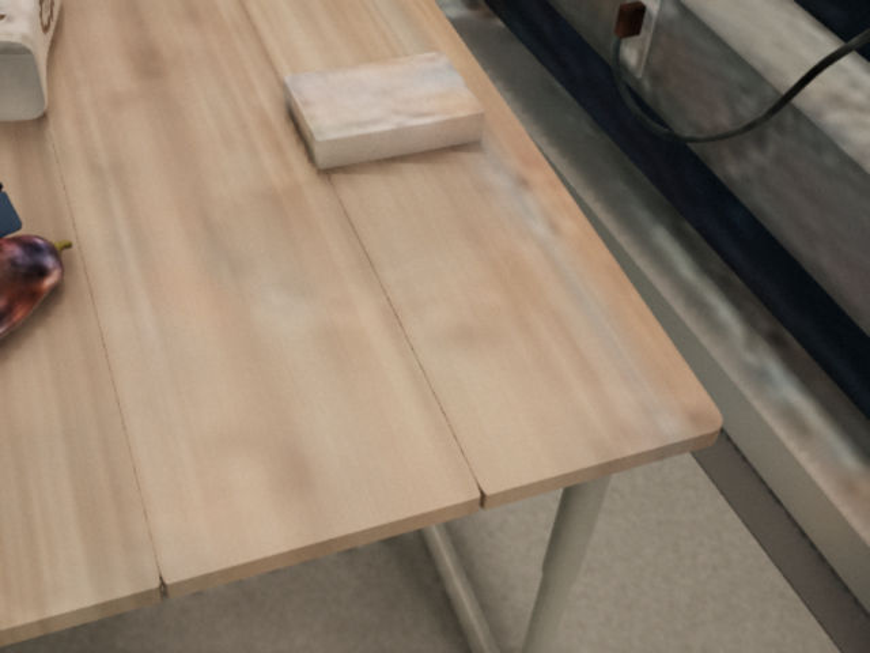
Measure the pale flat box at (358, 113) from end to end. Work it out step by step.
Actual size ≈ 11.8 cm
Edge pixels: (293, 124), (472, 94)
Size in pixels = √((472 - 293)² + (124 - 94)²) = 181 px
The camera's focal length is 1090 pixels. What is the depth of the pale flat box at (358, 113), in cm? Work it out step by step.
Distance from the camera = focal length × actual size / size in pixels = 1090 × 11.8 / 181 = 71.1 cm
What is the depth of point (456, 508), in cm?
52.8
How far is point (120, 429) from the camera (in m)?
0.54
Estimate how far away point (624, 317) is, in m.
0.62
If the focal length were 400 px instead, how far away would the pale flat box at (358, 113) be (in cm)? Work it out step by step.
Distance from the camera = focal length × actual size / size in pixels = 400 × 11.8 / 181 = 26.1 cm
